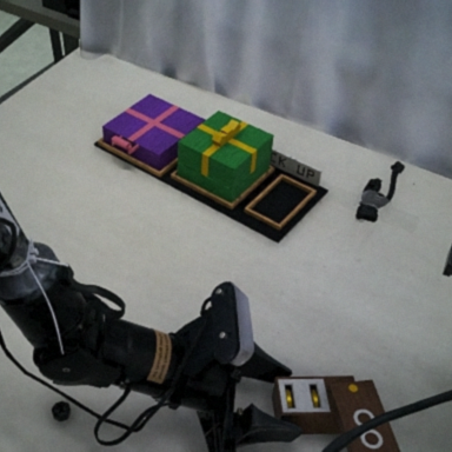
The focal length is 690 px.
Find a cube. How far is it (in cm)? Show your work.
Pixel: (223, 133)
Edge pixels: (191, 131), (260, 165)
Size in the image = √((260 - 191)² + (165 - 131)²) = 77 px
Actual size ≈ 10.0 cm
Depth = focal length × actual size / size in the image = 690 × 10.0 / 77 = 89.6 cm
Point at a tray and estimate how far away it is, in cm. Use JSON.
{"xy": [263, 198], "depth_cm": 89.9}
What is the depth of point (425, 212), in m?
0.884
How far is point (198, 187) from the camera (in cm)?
90.7
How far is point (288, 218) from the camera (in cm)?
86.4
